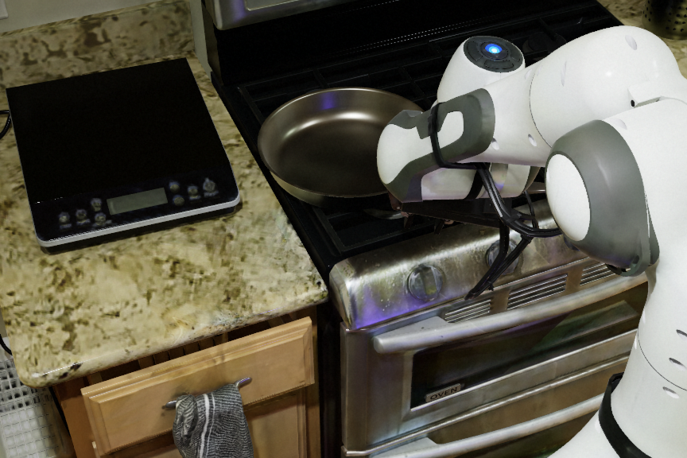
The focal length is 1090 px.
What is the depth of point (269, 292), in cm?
151.3
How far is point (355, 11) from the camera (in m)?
1.88
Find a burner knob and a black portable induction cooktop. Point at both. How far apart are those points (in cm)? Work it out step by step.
Burner knob: at (421, 281), depth ≈ 153.2 cm
Black portable induction cooktop: at (73, 141), depth ≈ 164.3 cm
Offset in the image plane ≈ 56.2 cm
Depth offset = 164.3 - 153.2 = 11.1 cm
Total distance = sqrt(offset in the image plane^2 + depth offset^2) = sqrt(56.2^2 + 11.1^2) = 57.3 cm
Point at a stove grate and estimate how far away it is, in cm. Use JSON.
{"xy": [573, 10], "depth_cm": 203.3}
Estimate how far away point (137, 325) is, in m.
1.46
